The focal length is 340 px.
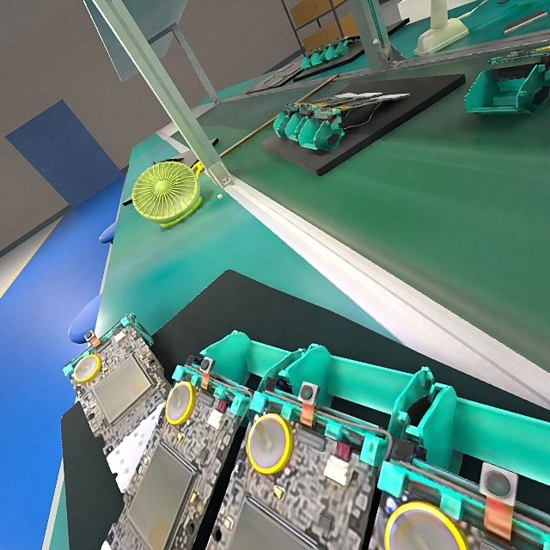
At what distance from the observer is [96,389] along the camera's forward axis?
10.96 inches

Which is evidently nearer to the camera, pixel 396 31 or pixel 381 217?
pixel 381 217

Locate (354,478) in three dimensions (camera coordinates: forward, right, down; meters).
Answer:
(0.127, 0.030, 0.076)

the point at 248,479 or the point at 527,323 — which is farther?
the point at 527,323

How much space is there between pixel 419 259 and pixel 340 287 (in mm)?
67

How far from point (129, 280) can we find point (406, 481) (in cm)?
54.8

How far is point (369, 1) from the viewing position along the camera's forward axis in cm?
70.0

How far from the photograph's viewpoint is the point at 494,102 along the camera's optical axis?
0.397m

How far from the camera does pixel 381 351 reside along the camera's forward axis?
0.698 feet

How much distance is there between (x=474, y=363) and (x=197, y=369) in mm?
163

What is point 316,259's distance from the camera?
0.345 m

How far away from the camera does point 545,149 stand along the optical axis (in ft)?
0.983

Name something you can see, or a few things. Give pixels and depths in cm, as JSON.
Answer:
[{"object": "lime desk fan", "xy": [168, 198], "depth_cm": 68.8}, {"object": "circuit board", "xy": [328, 124], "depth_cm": 50.5}]

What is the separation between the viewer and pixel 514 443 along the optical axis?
13.6cm

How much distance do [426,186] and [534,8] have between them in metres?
0.531

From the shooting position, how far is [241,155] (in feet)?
2.831

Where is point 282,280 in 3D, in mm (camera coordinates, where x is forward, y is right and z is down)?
(349, 7, 6)

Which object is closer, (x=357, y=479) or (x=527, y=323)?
(x=357, y=479)
